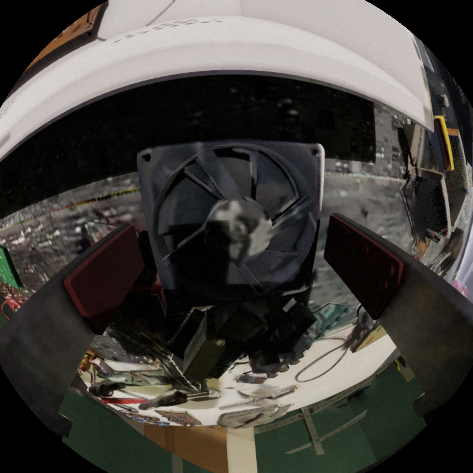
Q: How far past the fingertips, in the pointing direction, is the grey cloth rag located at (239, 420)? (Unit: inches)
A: 0.3 in
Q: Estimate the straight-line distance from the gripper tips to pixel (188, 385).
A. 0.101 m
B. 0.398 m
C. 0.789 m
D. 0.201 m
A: D
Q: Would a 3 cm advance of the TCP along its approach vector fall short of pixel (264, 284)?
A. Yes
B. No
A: B
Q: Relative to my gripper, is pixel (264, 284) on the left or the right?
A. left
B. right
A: B
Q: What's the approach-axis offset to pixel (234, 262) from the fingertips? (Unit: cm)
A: 0.6 cm
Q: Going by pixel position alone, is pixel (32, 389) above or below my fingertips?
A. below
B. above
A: A
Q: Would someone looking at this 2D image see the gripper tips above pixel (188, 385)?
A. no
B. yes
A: B
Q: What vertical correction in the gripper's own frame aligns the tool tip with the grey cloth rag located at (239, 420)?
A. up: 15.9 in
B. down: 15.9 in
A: B
